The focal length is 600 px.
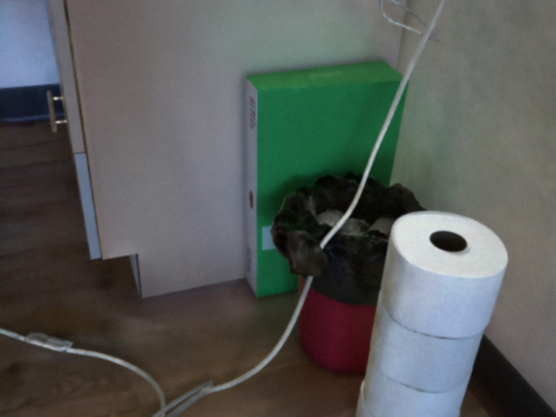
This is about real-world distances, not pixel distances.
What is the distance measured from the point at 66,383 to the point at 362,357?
45.9 centimetres

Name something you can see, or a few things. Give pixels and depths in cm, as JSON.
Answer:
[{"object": "cabinet door", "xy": [70, 104], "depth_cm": 87.0}]

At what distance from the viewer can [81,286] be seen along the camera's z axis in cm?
111.9

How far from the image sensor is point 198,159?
99.0 cm

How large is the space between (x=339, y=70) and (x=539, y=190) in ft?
1.182

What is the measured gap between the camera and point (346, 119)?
95.2 centimetres

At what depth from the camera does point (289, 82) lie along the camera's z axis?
0.910 metres

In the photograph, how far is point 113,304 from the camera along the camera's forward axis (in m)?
1.082

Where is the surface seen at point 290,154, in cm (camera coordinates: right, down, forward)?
(2.0, -8.6, 96.1)

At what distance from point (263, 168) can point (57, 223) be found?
1.832 ft

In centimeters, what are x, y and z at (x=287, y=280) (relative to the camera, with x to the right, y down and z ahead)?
(1.8, 13.2, 111.4)

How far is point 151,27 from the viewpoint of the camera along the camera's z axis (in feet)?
2.798

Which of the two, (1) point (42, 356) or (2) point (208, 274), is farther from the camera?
(2) point (208, 274)

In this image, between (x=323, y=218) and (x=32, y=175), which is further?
(x=32, y=175)

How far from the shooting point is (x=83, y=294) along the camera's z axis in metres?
1.102

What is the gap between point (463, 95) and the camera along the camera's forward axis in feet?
2.893

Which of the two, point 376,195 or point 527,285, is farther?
point 376,195

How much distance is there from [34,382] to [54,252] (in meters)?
0.337
